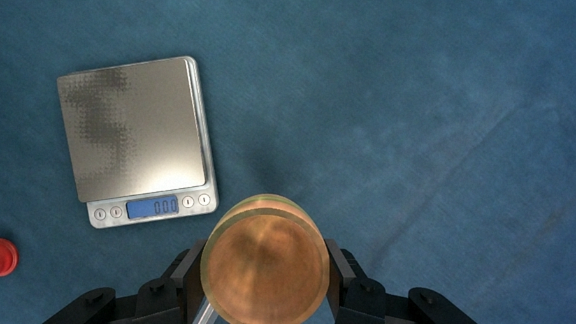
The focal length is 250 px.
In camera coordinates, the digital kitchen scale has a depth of 7 inches.
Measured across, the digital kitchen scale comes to 4 inches.
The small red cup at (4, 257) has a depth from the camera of 8 inches.
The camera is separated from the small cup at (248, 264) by 6 inches.
